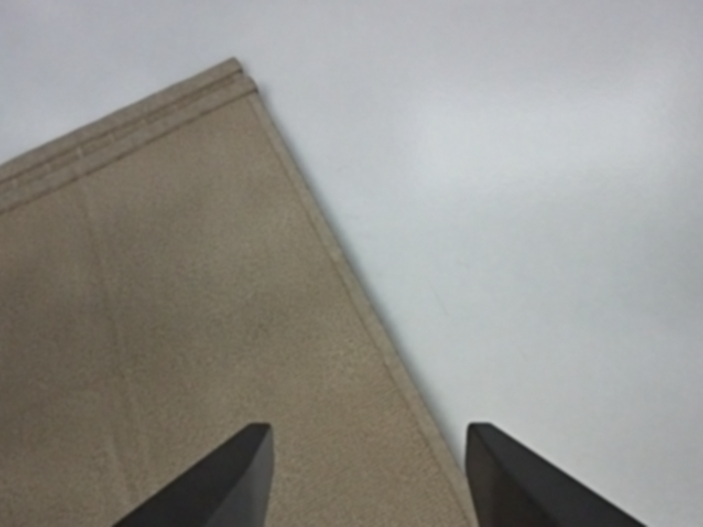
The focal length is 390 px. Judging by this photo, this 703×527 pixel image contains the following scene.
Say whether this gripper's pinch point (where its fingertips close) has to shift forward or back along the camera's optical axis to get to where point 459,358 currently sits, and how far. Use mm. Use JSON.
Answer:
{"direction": "forward", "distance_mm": 168}

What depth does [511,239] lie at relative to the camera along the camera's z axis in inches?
10.37

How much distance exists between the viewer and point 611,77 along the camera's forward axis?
0.297 m

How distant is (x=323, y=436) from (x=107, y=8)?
45.3cm

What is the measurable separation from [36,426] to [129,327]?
0.080m

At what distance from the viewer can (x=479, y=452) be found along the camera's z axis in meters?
0.064

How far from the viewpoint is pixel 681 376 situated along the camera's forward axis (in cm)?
22.4

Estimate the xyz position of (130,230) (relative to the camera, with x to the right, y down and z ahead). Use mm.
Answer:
(-163, -25, 290)

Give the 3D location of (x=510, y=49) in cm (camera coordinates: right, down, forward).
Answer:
(13.0, -17.5, 31.7)

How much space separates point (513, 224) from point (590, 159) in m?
0.077

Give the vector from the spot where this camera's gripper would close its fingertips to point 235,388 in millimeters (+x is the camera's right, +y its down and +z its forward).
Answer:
(-75, 43, 169)

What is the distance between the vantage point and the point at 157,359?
0.254 m

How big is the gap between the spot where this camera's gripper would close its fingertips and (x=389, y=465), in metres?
0.165

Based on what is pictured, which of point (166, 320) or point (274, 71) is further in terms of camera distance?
point (274, 71)

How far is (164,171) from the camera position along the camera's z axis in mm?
305

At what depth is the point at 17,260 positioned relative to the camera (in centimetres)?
29.2

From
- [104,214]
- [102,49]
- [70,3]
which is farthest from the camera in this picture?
[70,3]

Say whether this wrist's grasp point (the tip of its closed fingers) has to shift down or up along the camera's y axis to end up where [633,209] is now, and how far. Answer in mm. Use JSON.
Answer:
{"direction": "up", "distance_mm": 72}

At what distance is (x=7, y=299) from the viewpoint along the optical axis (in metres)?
0.282

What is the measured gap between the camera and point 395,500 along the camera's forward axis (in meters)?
0.212

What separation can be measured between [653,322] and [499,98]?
191 mm

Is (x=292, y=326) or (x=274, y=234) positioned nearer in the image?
(x=292, y=326)

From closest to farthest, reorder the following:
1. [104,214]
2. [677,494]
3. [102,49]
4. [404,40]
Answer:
[677,494] → [104,214] → [404,40] → [102,49]

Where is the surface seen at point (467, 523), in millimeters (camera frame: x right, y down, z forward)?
(61, 136, 203)

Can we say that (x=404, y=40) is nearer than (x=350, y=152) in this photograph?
No

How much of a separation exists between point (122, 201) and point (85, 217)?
30 millimetres

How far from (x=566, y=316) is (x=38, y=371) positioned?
1.130 ft
